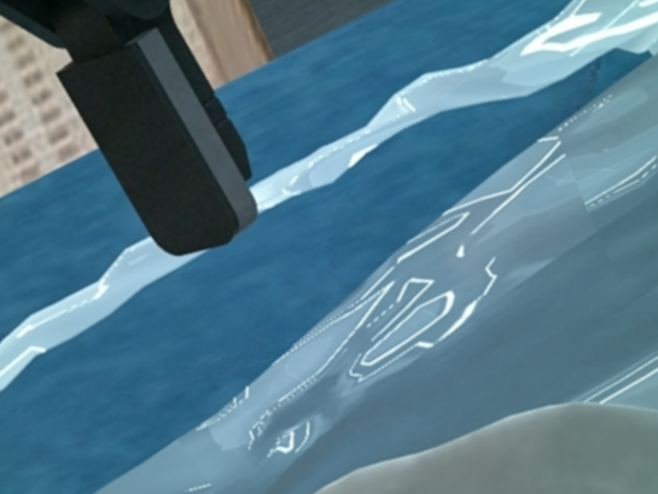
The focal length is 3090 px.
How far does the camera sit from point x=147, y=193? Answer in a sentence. It's 0.523 metres away.
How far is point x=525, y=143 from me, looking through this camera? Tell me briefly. 0.934 metres, roughly.
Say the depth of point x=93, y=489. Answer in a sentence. The depth is 0.831 metres.
